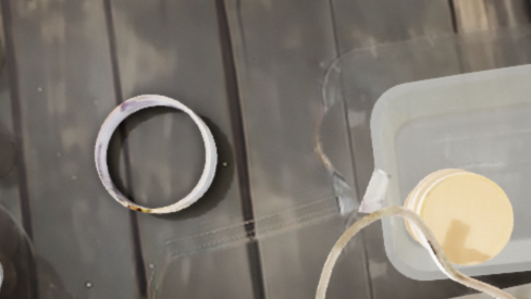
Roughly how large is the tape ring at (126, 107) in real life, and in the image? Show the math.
Actual span ≈ 8.7 cm
Opposite edges: (94, 153), (216, 153)
Span in the image = 216 − 94 = 122 px
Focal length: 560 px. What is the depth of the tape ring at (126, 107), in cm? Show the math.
Distance = focal length × actual span / span in the image = 560 × 8.7 / 122 = 39.9 cm
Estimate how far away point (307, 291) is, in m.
0.391
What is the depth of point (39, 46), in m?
0.423
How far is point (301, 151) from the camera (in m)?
0.396
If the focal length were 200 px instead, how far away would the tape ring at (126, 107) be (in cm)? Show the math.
Distance = focal length × actual span / span in the image = 200 × 8.7 / 122 = 14.3 cm
